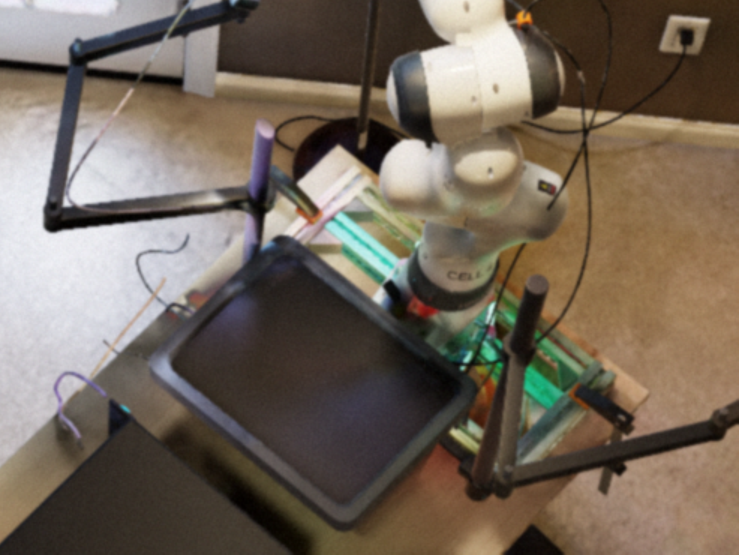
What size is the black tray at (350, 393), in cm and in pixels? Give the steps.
True size ≈ 37.4 cm
Edges: (211, 296), (422, 469)
Apparent size = √((422 − 211)² + (469 − 296)²) = 273 px
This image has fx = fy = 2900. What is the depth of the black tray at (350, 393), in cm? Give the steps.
Distance from the camera = focal length × true size ÷ apparent size = 2900 × 37.4 ÷ 273 = 397.3 cm
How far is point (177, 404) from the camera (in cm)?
414.2
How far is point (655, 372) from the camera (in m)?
5.04
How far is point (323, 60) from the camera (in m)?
5.14
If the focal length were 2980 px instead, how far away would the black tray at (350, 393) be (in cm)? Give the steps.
Distance from the camera = focal length × true size ÷ apparent size = 2980 × 37.4 ÷ 273 = 408.2 cm
